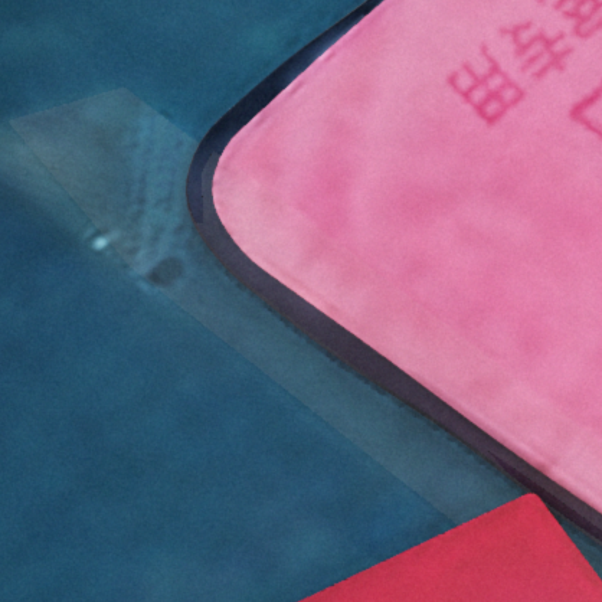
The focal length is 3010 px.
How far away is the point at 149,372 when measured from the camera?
3.068 feet

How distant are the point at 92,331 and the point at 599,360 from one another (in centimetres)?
15.9

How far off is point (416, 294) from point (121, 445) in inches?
4.24

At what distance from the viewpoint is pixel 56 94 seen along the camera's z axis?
3.293 feet

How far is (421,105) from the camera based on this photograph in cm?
99.6

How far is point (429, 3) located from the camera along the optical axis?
102.0 cm

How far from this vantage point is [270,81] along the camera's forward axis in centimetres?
100.0

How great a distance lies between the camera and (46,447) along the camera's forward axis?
0.917m

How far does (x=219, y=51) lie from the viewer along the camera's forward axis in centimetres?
101.8

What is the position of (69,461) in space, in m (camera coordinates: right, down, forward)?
(-0.070, 0.049, 0.914)

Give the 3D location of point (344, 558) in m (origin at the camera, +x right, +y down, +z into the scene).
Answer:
(0.013, 0.076, 0.896)

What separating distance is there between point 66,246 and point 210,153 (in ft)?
0.192

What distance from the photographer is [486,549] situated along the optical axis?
878 mm

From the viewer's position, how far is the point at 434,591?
2.848 feet

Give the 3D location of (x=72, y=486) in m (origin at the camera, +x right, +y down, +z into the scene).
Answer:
(-0.069, 0.056, 0.908)
